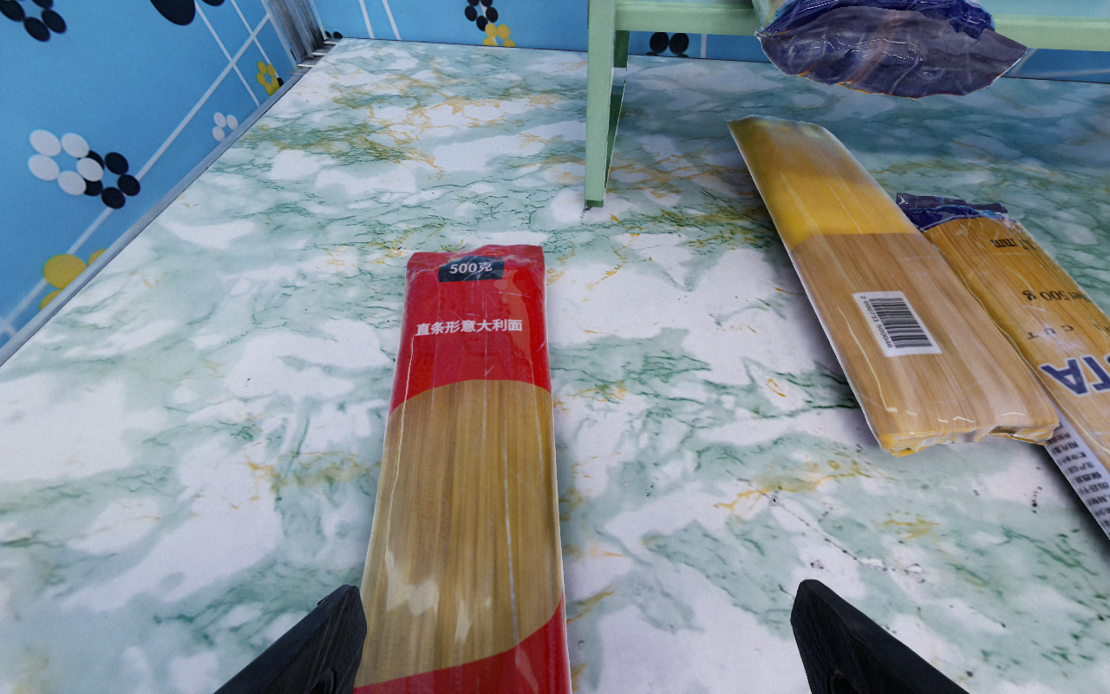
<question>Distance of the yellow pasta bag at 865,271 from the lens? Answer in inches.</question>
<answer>The camera is 8.9 inches from the yellow pasta bag at 865,271.</answer>
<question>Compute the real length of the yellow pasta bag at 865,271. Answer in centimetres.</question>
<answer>Looks like 24.3 centimetres.</answer>
